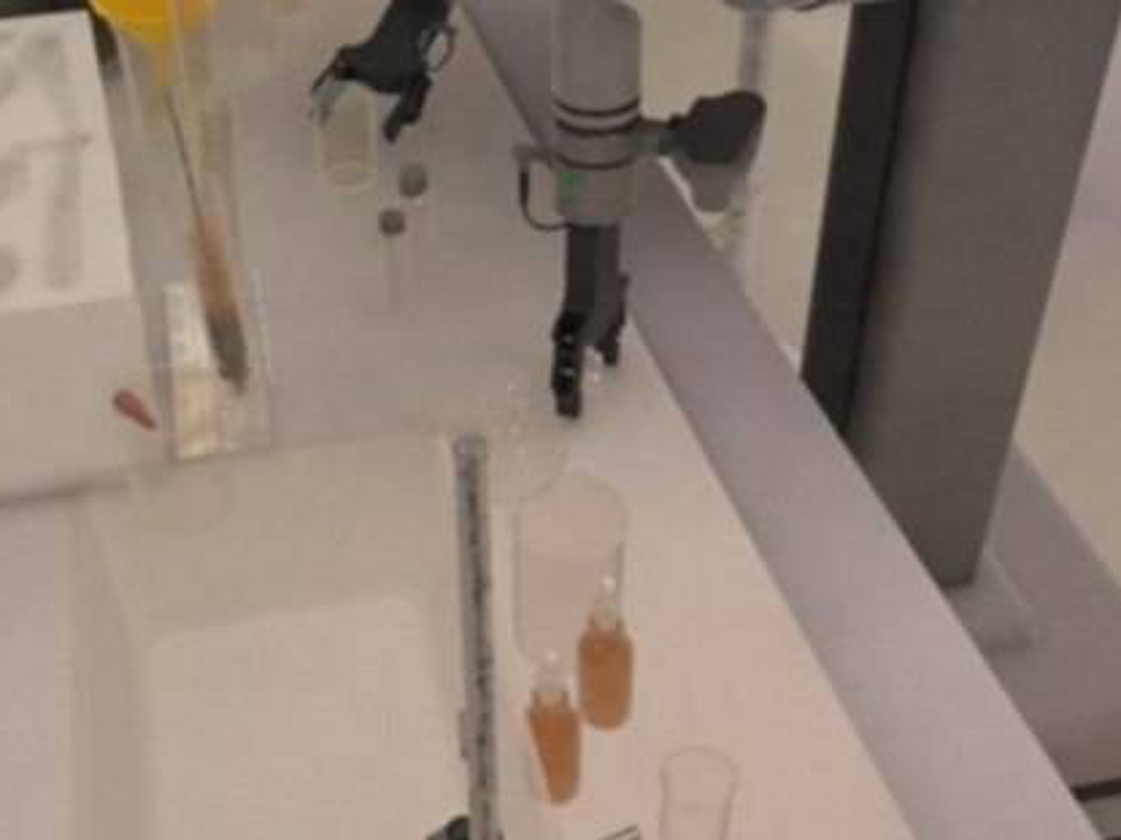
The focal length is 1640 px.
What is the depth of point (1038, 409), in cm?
244.5
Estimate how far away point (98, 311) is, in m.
1.072
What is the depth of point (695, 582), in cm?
108.4
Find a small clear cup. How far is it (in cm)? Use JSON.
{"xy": [706, 814], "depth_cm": 88.9}
